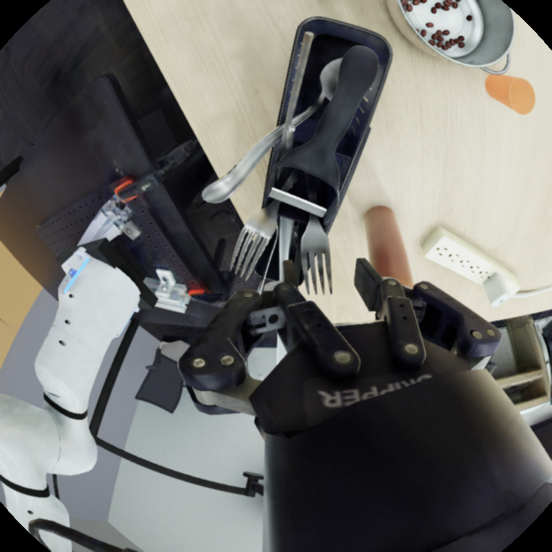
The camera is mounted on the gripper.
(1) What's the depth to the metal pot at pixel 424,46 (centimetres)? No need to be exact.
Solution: The metal pot at pixel 424,46 sits about 12 centimeters away.
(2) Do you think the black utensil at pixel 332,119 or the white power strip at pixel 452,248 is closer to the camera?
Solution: The black utensil, by the look of it.
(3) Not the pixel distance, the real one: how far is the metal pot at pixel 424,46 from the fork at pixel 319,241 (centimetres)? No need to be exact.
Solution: About 22 centimeters.
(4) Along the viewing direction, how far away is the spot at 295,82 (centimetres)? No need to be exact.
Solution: That's 10 centimeters.
